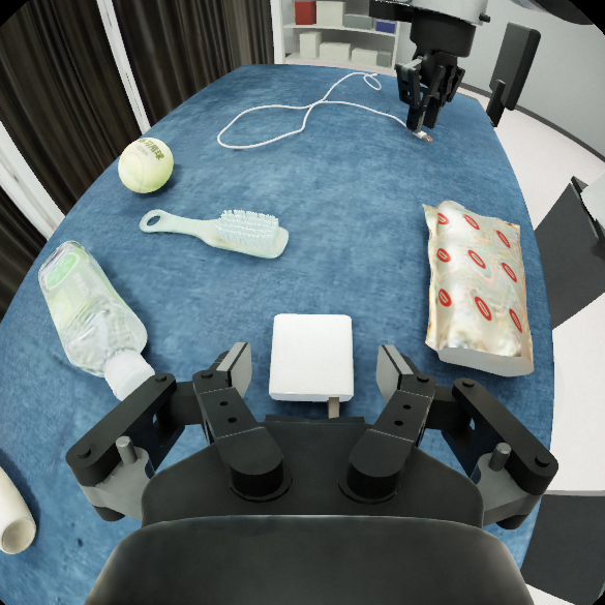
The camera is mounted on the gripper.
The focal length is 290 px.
Order the white charger block seen at (297, 340) and the tennis ball seen at (148, 165) by distance to the camera: which is closest? Use a full sentence. -> Out of the white charger block seen at (297, 340) and the tennis ball seen at (148, 165), closest to the camera is the white charger block.
I need the actual distance from the clear bottle seen at (89, 298) to the tennis ball seen at (148, 165), not the on-screen one. Use a full sentence. -> As the crow flies, the clear bottle seen at (89, 298) to the tennis ball seen at (148, 165) is 164 millimetres.
How far off is the point at (16, 432) from whoever took this picture? Use a full sentence. -> In camera coordinates, the point at (16, 432) has a depth of 154 millimetres.
Depth to the brush seen at (252, 231), please. Use a full sentence. -> The z-distance from the camera to the brush seen at (252, 231) is 221 millimetres.
which is nearer, the point at (388, 410) or the clear bottle seen at (89, 298)
Use a full sentence. -> Depth-wise, of the point at (388, 410) and the clear bottle seen at (89, 298), the nearer is the point at (388, 410).
Pick the farther one: the point at (591, 256) or the point at (423, 224). Use a full sentence. -> Given the point at (591, 256) and the point at (423, 224), the farther one from the lens is the point at (591, 256).
